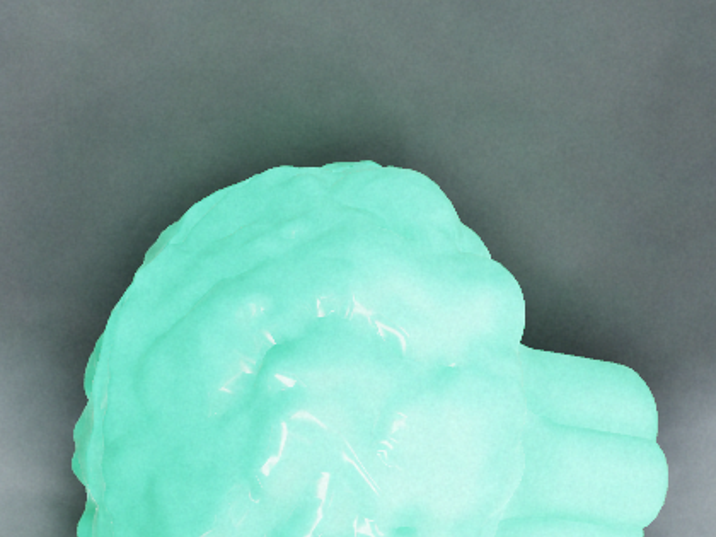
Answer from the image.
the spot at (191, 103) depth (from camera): 25 centimetres
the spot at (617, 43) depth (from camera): 25 centimetres
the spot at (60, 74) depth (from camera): 25 centimetres
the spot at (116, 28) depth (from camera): 24 centimetres
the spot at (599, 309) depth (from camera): 26 centimetres
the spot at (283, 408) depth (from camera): 21 centimetres
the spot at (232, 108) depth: 25 centimetres
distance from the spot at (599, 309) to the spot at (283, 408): 6 centimetres
